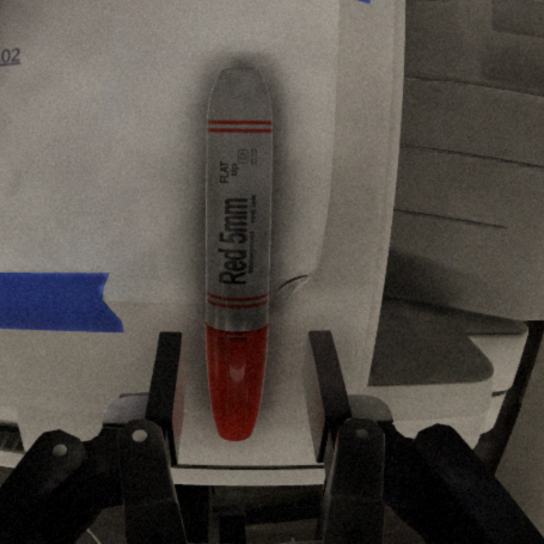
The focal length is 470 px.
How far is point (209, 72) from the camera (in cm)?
14.6
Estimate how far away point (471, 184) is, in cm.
22.7
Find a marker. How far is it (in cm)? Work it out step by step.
Position in the image: (240, 208)
Endpoints: (236, 331), (240, 67)
Size in pixels = sqrt((240 - 236)**2 + (331 - 67)**2) = 264 px
Physical size ~ 8.5 cm
Depth = focal length * physical size / size in pixels = 470 * 8.5 / 264 = 15.1 cm
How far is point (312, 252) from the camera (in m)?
0.168
